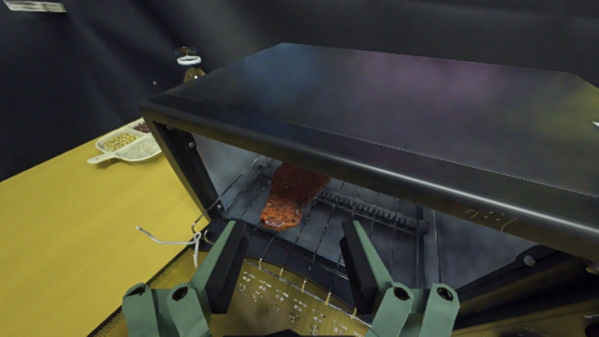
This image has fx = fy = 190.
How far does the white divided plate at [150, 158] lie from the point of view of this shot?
Looking through the camera, the white divided plate at [150, 158] is about 37.0 cm away.
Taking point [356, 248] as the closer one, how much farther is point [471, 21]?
Measured from the camera, point [471, 21] sits behind point [356, 248] by 29.2 cm.
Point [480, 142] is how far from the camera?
The z-distance from the camera to point [480, 142] is 10.1 cm.
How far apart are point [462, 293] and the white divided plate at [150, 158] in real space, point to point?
Going straight from point [462, 293] to the white divided plate at [150, 158] covers 48.7 cm.
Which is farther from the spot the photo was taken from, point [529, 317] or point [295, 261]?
Comparing point [529, 317] with point [295, 261], the object at greater depth is point [295, 261].
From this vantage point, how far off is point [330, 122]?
Point [330, 122] is at a depth of 11.8 cm.
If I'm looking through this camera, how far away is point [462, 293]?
As far as I can tell, point [462, 293] is 14.1 cm from the camera.
